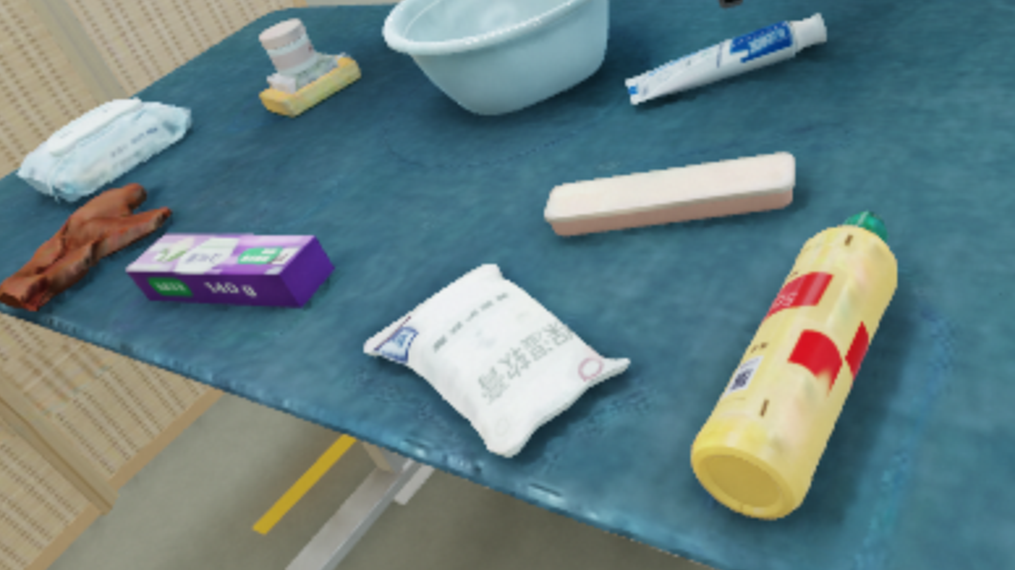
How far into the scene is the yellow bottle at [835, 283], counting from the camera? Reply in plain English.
It's roughly 498 mm from the lens.
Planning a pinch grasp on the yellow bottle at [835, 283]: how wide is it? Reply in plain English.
Probably around 60 mm.
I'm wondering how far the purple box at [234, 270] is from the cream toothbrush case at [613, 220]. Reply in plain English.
About 334 mm.
